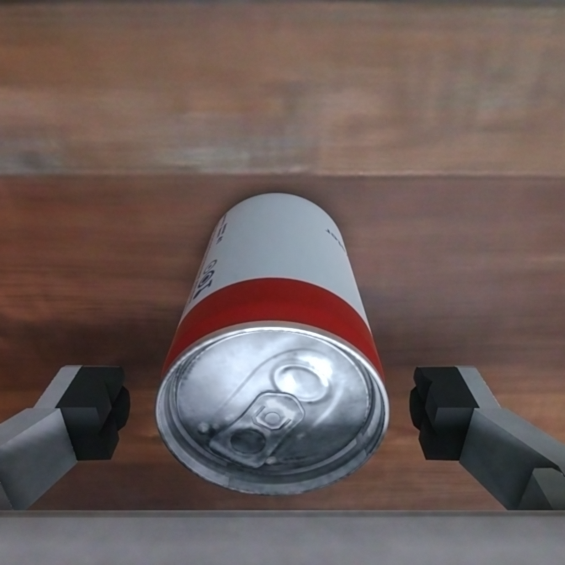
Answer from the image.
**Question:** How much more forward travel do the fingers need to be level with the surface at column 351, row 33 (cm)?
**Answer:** 6.6cm.

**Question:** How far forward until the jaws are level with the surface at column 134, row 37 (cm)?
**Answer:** 6.6cm.

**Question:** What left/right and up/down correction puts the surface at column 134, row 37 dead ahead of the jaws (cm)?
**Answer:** Left by 4.3cm, up by 8.4cm.

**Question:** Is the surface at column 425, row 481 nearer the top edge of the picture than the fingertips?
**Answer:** No.

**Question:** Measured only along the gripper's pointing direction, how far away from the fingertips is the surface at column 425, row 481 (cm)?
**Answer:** 6.9cm.

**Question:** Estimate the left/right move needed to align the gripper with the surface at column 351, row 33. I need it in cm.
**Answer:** Right by 2.5cm.

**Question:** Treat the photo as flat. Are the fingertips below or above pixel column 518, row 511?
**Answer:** Above.

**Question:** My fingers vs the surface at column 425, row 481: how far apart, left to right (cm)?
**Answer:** Right by 8.4cm.

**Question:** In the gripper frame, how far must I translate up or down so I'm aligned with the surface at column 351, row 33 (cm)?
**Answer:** Up by 8.6cm.

